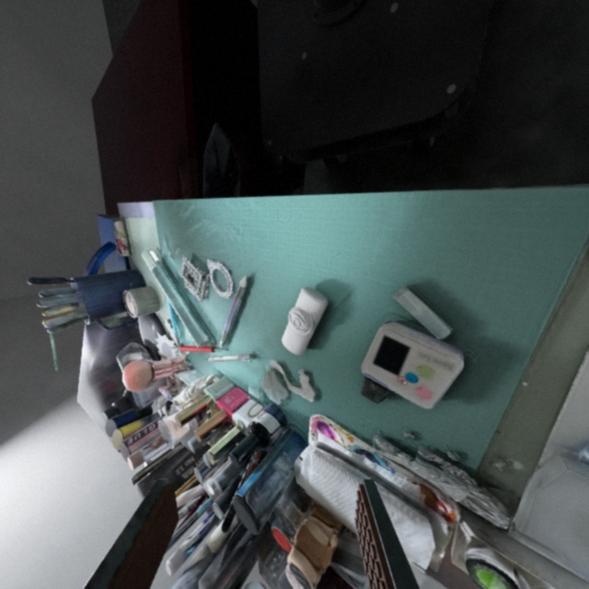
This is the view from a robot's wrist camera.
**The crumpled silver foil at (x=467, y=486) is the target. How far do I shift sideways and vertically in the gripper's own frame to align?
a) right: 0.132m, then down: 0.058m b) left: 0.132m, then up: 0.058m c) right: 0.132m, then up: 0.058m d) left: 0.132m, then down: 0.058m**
a

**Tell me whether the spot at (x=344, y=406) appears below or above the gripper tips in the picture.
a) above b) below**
a

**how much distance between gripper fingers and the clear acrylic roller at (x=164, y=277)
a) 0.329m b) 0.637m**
a

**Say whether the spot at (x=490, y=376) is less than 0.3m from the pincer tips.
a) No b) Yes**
b

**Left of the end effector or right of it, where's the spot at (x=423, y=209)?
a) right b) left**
a

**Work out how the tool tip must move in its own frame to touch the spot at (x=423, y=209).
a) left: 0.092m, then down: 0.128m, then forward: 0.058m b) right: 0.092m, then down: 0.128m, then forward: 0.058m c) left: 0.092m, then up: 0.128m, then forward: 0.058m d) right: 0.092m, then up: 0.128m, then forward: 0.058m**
d

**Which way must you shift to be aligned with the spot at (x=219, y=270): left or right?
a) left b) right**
a

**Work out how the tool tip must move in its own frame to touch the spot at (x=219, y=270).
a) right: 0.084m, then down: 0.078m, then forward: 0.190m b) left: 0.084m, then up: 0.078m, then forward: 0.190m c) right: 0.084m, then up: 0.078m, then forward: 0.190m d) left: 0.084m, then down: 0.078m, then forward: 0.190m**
b

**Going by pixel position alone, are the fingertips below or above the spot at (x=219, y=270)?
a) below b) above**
a

